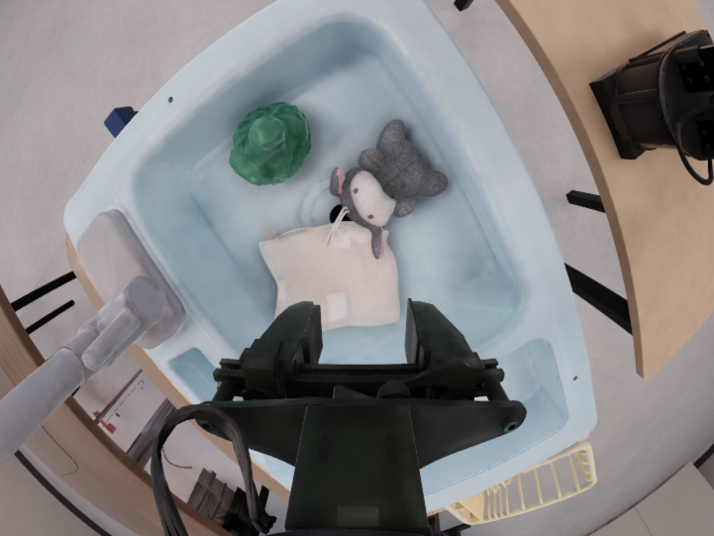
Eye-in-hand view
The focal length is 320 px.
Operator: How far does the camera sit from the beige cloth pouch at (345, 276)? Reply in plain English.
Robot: It's about 204mm away.
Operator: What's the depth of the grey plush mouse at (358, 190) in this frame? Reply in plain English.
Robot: That's 178mm.
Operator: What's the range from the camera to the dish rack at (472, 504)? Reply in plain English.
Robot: Estimated at 312mm.
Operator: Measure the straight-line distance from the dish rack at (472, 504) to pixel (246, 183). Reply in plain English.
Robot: ~435mm
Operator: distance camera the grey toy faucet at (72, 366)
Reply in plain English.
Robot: Roughly 103mm.
